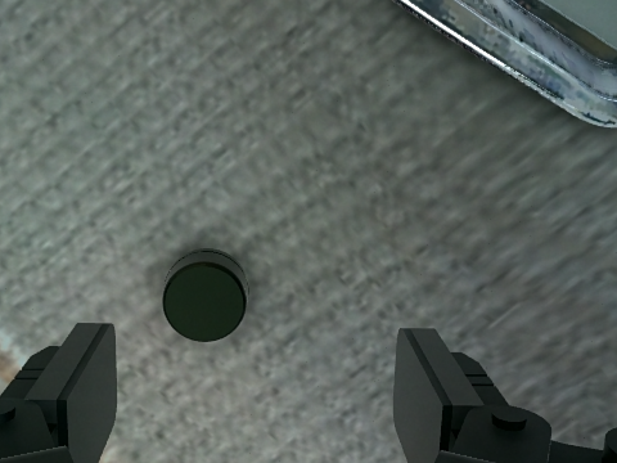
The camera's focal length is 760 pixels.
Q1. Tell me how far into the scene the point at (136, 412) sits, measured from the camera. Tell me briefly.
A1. Maybe 29.5 centimetres.

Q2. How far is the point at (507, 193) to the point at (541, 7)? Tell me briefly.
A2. Roughly 6.7 centimetres in a straight line.

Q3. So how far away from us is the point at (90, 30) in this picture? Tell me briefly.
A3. Maybe 26.1 centimetres.

